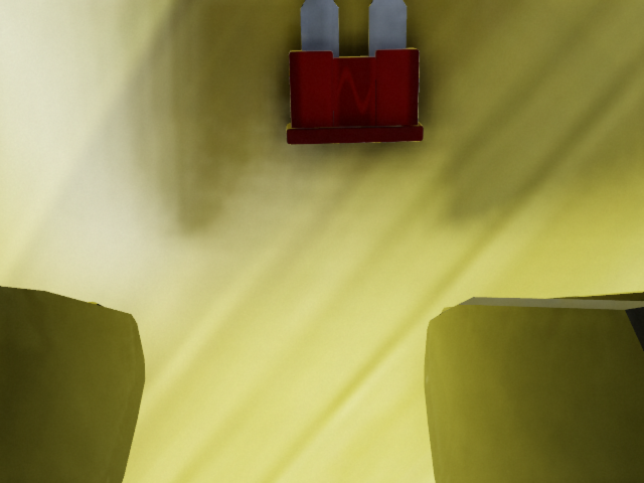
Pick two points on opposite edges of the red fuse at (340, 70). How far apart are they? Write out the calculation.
True size ≈ 1.8 cm
Endpoints: (288, 72), (419, 69)
Size in the image = √((419 - 288)² + (72 - 69)²) = 131 px
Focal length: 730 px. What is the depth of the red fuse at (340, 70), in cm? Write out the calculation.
Depth = focal length × true size / size in the image = 730 × 1.8 / 131 = 10.0 cm
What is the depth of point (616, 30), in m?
0.102
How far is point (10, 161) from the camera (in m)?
0.107
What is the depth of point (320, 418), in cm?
13.0
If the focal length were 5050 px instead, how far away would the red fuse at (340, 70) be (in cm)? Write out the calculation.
Depth = focal length × true size / size in the image = 5050 × 1.8 / 131 = 69.4 cm
